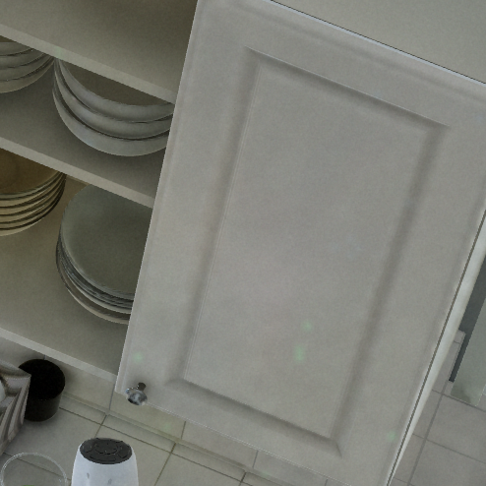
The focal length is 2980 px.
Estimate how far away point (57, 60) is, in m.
3.553
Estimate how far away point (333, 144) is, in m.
3.320
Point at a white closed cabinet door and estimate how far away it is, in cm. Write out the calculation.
Pixel: (270, 229)
Opposite edges: (157, 189), (454, 296)
Size in pixels = √((454 − 157)² + (296 − 189)²) = 316 px
True size ≈ 36.9 cm
Depth = focal length × true size ÷ size in pixels = 2980 × 36.9 ÷ 316 = 348.0 cm
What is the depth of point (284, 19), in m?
3.205
